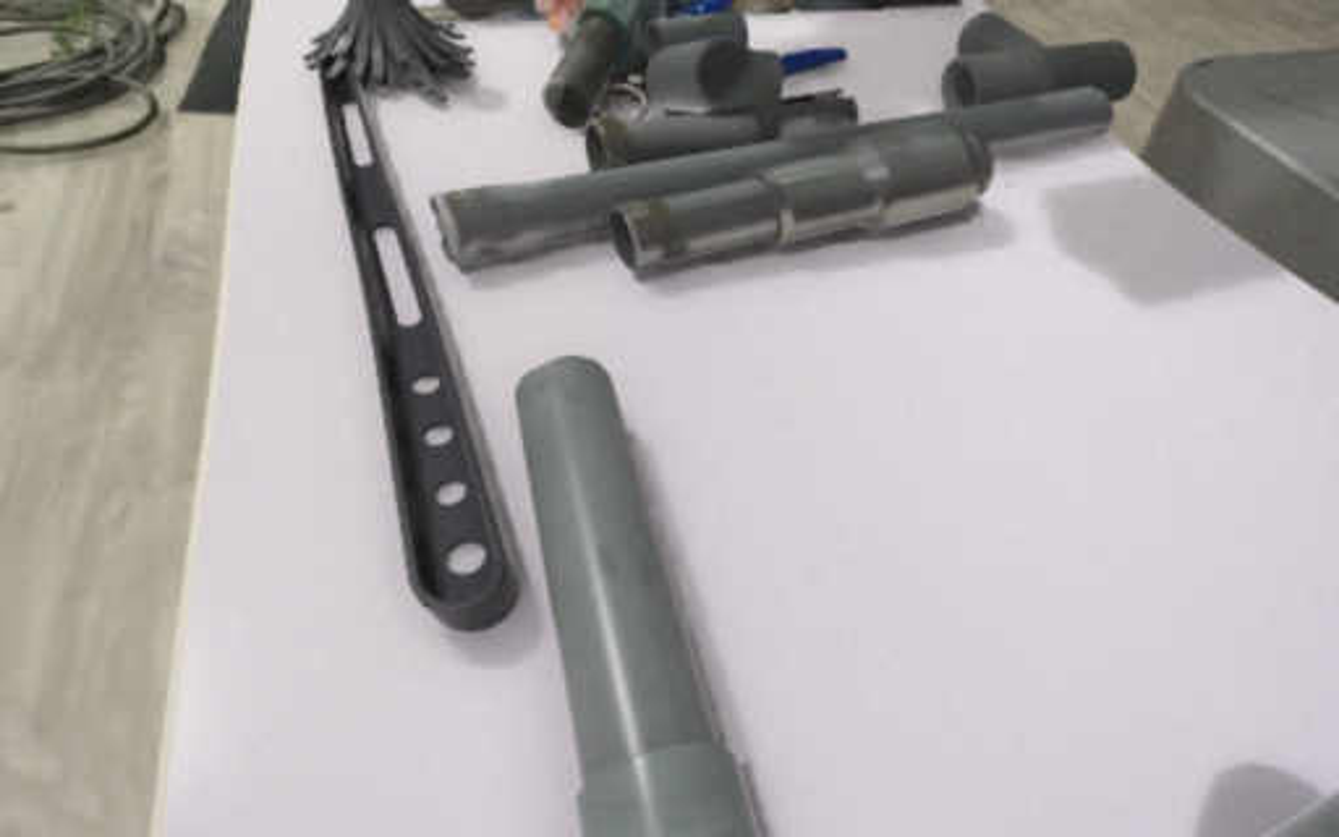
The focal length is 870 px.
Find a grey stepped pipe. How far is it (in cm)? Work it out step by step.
Pixel: (853, 189)
Edges: (614, 243), (990, 154)
Size in the image = sqrt((990 - 614)^2 + (243 - 154)^2) = 386 px
True size: about 14.3 cm
Distance from the camera = focal length * true size / size in the image = 870 * 14.3 / 386 = 32.2 cm
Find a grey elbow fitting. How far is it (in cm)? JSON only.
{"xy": [746, 77], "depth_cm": 33.8}
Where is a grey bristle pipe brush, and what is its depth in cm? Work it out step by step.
Pixel: (383, 19)
Edges: (319, 36), (467, 57)
Size in the image = sqrt((467 - 319)^2 + (57 - 36)^2) = 149 px
True size: about 6.4 cm
Distance from the camera = focal length * true size / size in the image = 870 * 6.4 / 149 = 37.4 cm
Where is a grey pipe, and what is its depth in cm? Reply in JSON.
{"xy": [639, 639], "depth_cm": 17.1}
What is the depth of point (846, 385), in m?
0.27
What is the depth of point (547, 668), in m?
0.20
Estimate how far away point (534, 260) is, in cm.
30.3
